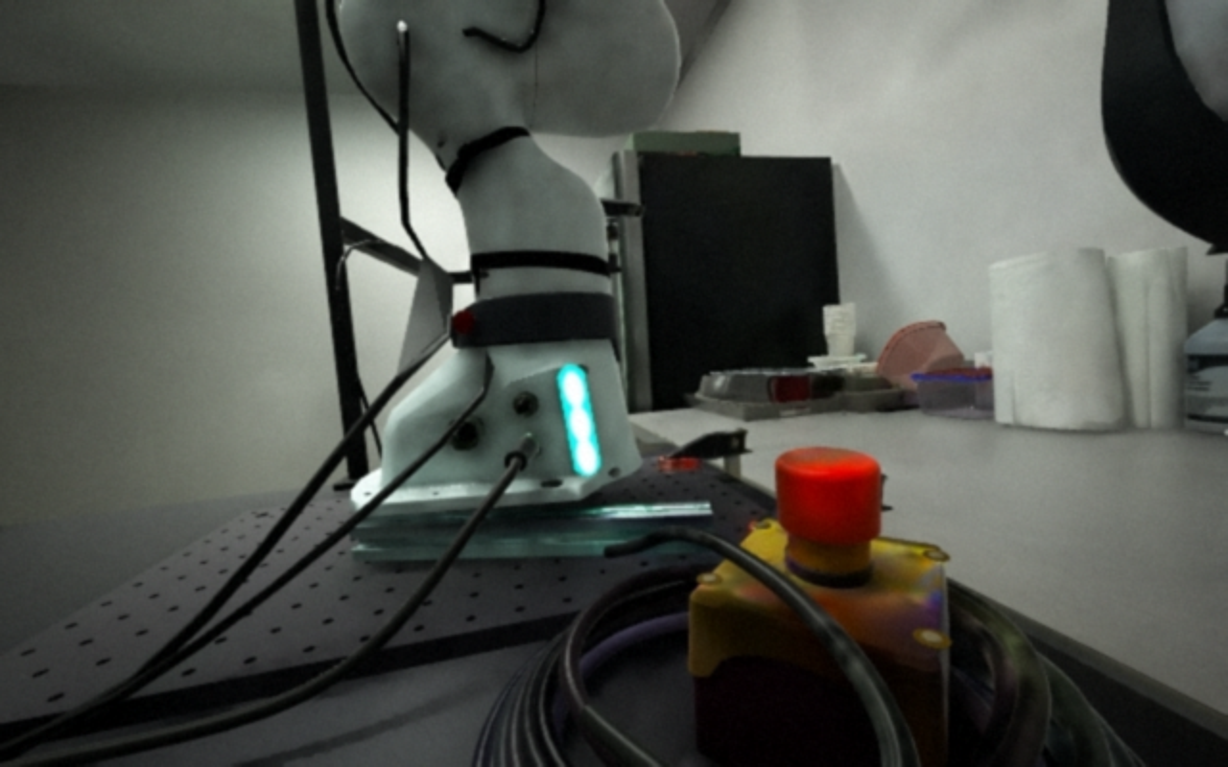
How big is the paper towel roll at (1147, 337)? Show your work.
Actual size ≈ 27.6 cm
Opposite edges: (1147, 251), (1147, 429)
Apparent size = 429 - 251 = 178 px
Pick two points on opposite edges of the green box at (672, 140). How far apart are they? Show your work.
Actual size ≈ 40.1 cm
Opposite edges: (627, 140), (740, 142)
Apparent size = √((740 - 627)² + (142 - 140)²) = 113 px
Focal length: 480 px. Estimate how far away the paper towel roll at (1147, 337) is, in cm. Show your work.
Depth = focal length · actual size / apparent size = 480 · 27.6 / 178 = 74.4 cm
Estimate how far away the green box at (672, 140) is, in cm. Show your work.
Depth = focal length · actual size / apparent size = 480 · 40.1 / 113 = 170.3 cm
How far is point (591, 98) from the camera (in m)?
0.365
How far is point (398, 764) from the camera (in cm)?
17.6
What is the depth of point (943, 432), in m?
0.840
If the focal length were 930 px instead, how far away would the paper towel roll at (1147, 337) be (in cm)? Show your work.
Depth = focal length · actual size / apparent size = 930 · 27.6 / 178 = 144.2 cm
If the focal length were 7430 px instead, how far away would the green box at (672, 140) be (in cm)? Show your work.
Depth = focal length · actual size / apparent size = 7430 · 40.1 / 113 = 2636.7 cm
